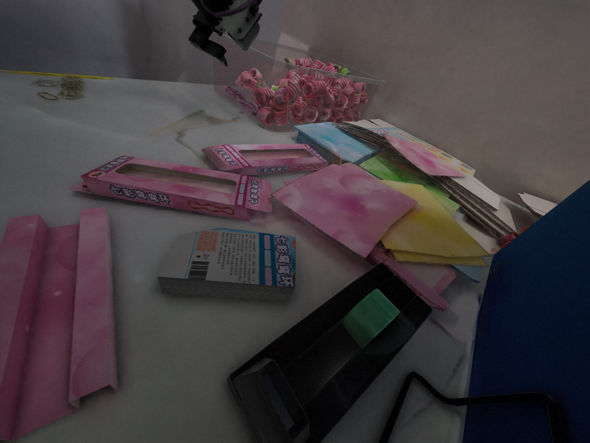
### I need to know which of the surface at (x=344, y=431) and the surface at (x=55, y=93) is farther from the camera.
the surface at (x=55, y=93)

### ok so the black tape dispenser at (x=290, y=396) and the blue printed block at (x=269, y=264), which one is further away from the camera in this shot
the blue printed block

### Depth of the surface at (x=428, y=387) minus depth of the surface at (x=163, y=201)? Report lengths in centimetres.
approx. -7.2 centimetres

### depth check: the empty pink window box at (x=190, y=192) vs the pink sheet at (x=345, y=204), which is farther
the pink sheet

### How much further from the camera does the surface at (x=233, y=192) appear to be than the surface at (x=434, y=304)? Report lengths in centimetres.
approx. 5.7 centimetres

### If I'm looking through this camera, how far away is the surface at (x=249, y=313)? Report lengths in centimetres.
approx. 20.5 centimetres

